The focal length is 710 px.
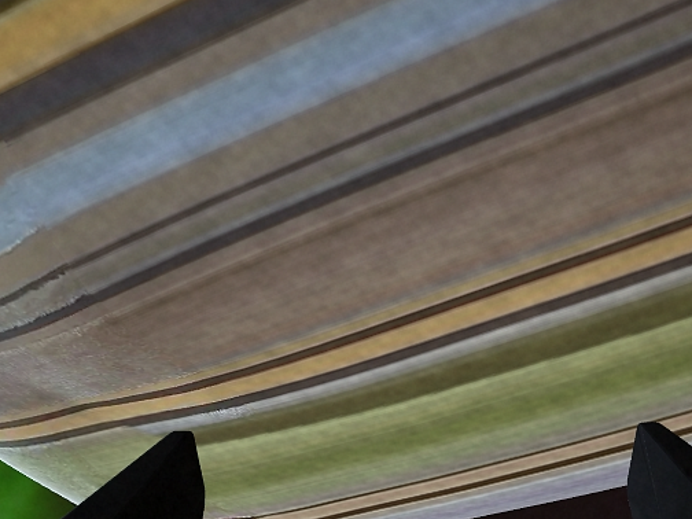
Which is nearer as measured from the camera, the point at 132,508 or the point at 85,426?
the point at 132,508

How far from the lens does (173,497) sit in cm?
9.8

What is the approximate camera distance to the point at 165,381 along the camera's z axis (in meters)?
0.204

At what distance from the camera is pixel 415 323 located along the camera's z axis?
181 millimetres

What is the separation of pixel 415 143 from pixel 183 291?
67mm

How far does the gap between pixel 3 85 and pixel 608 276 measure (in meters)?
0.142

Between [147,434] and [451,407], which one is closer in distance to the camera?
[451,407]

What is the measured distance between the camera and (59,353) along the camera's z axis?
0.192 meters

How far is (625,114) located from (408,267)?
2.37 inches

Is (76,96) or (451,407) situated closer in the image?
(76,96)

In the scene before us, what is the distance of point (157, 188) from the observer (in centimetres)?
16.2

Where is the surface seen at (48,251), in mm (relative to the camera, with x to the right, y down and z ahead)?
(-67, -2, 171)

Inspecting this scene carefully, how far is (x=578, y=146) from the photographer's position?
0.148 metres

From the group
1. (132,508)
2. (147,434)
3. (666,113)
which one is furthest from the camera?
(147,434)

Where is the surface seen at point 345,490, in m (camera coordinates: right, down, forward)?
(0.001, 0.076, 0.239)

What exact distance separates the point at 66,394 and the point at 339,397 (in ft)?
0.263

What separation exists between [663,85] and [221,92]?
9.1cm

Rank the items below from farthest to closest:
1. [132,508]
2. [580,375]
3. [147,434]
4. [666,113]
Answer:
[147,434]
[580,375]
[666,113]
[132,508]

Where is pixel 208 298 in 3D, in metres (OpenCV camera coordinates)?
(-0.033, 0.009, 0.177)

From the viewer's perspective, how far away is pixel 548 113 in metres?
0.144

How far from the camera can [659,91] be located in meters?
0.140

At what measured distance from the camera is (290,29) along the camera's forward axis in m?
0.141

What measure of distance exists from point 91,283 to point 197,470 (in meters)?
0.079
